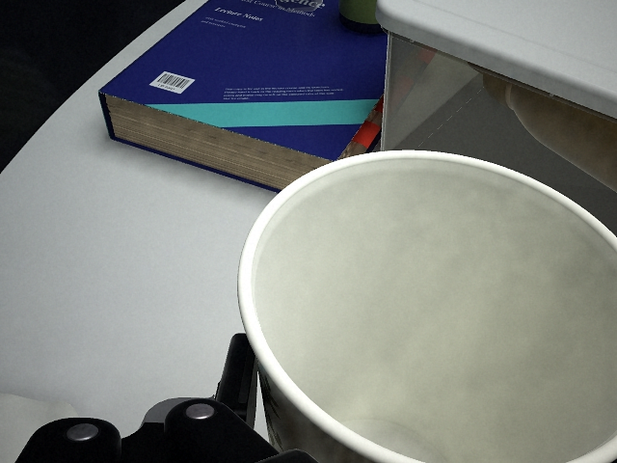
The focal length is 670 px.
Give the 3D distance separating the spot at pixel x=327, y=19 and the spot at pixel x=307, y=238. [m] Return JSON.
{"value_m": 0.42}
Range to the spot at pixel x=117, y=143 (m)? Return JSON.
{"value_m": 0.51}
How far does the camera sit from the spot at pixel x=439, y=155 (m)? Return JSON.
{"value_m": 0.17}
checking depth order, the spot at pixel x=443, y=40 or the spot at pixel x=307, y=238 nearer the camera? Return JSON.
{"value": "spot at pixel x=307, y=238"}
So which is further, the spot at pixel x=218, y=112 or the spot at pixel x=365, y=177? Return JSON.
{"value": "spot at pixel x=218, y=112"}
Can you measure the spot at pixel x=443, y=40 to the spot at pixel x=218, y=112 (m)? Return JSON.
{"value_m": 0.16}
